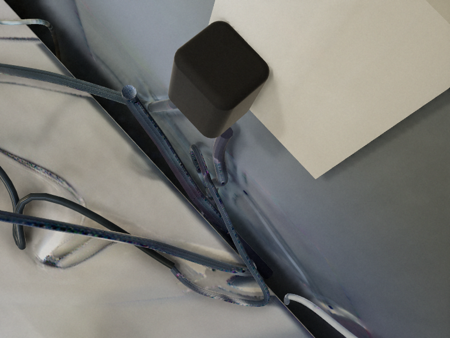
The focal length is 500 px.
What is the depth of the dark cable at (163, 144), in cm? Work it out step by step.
Actual span ≈ 14.4 cm
Edges: (124, 86), (234, 248)
Span in the image = √((234 - 124)² + (248 - 86)²) = 196 px
Depth = focal length × actual span / span in the image = 500 × 14.4 / 196 = 36.7 cm
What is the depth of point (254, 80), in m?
0.195
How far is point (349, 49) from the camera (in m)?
0.157
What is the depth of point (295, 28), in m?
0.170
